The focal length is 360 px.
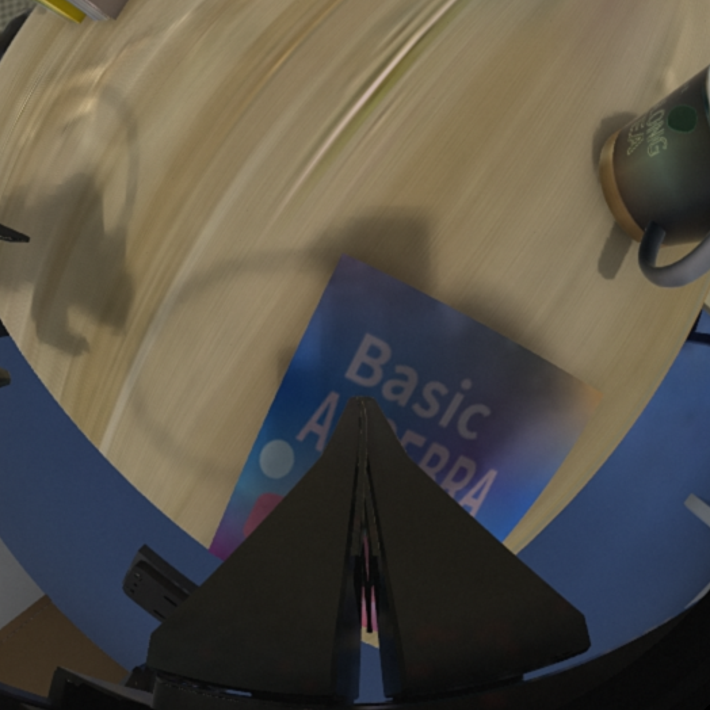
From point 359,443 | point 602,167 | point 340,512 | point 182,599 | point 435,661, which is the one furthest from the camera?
point 182,599

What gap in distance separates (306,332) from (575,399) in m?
0.14

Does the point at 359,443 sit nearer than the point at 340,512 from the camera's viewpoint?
No

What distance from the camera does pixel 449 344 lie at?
0.530 feet

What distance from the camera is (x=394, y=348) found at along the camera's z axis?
0.542ft

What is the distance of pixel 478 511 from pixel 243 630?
0.17 meters

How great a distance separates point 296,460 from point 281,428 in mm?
19

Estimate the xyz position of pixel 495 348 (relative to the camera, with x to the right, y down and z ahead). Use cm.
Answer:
(6.5, -0.2, 15.9)

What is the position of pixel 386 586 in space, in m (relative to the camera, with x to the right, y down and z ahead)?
(0.004, 0.027, 0.037)

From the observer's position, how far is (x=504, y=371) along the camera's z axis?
16.0cm

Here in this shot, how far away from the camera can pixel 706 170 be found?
7.9cm

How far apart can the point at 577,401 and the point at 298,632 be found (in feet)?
0.57

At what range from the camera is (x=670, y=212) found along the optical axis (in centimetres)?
11.6

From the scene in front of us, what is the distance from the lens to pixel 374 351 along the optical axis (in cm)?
16.7

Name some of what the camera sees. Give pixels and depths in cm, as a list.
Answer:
- black mug (695,171): 8.6 cm

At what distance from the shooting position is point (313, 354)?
6.72 inches

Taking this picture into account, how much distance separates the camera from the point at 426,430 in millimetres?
170

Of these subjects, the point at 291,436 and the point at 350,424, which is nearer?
the point at 350,424
